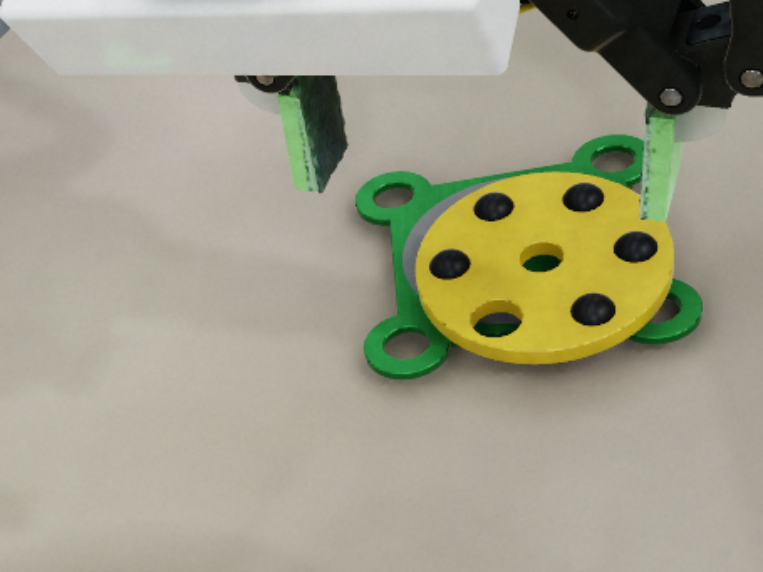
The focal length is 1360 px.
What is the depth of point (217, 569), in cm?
37.3
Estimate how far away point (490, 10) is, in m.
0.197
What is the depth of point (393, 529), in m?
0.368
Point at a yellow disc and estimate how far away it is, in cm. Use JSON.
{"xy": [584, 228], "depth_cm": 40.9}
